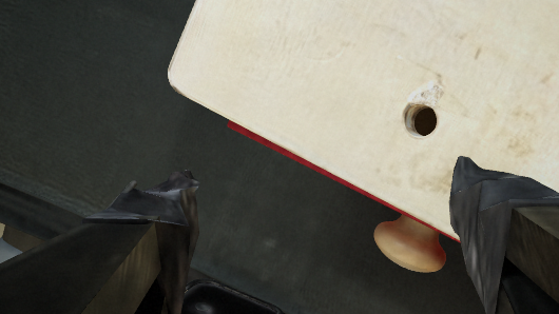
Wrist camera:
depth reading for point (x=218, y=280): 324 mm
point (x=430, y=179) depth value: 179 mm
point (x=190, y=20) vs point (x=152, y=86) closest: Point (x=190, y=20)
